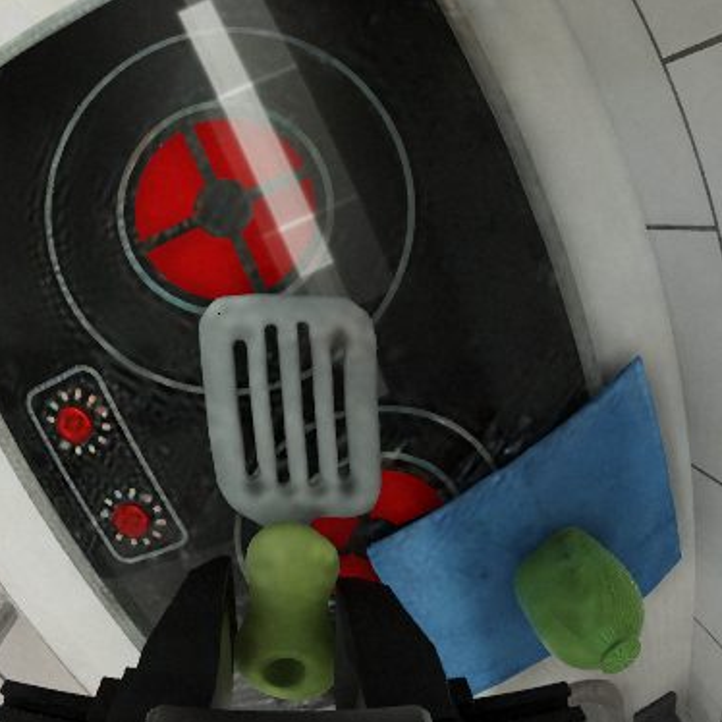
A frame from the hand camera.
Please tell me the depth of the spatula at x=277, y=632 as seen from the camera.
98 millimetres
Which lies at a shorter distance from the camera: the point at x=165, y=292 or the point at x=556, y=489?
The point at x=165, y=292
The spatula at x=277, y=632 from the point at x=537, y=483, distance?
100 millimetres
What is the depth value of the point at x=53, y=284?
134 millimetres
Camera distance of the point at x=120, y=170?
130 millimetres
Work out how far the point at x=240, y=620 is from the camera's viewpoint.
169 millimetres
What's the camera depth reading for the point at x=537, y=483?
164 millimetres
